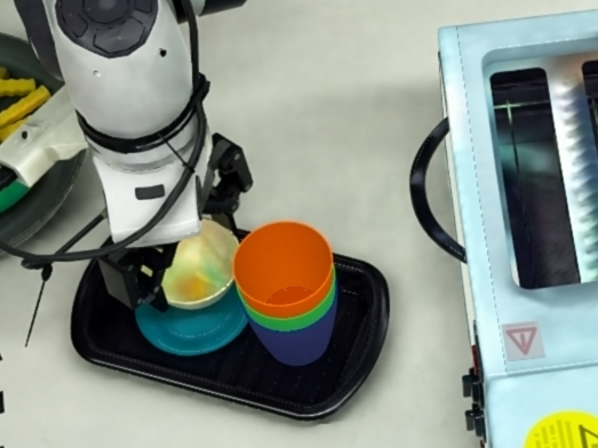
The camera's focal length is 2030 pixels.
Tell me the distance from the viewpoint to the orange cup located at (264, 277). (in meters) 1.63 m
Tell me the distance from the viewpoint to the green cup located at (308, 318). (in meters) 1.57 m
Is the orange cup located at (264, 277) small enough across to fit a 0.15 m opening? Answer yes or no. yes
How far apart are the green cup located at (308, 318) and the orange cup located at (264, 277) in real space, point to point (meters)? 0.07 m
